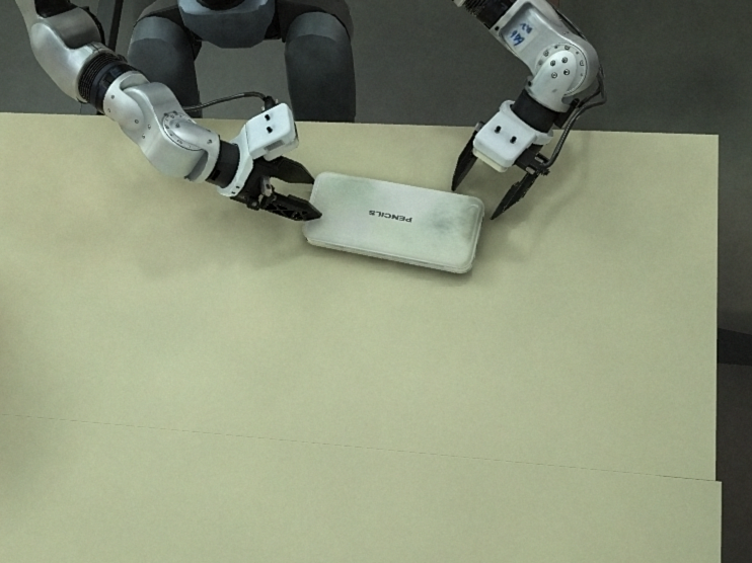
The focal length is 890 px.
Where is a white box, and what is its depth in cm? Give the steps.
Pixel: (424, 242)
Endpoints: (386, 259), (400, 184)
Apparent size = sqrt((400 - 386)^2 + (259 - 184)^2) = 76 px
Real size ≈ 9.0 cm
Depth = focal length * real size / apparent size = 890 * 9.0 / 76 = 105.4 cm
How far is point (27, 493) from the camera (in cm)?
105.3
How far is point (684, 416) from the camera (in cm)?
95.9
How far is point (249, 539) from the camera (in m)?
1.00
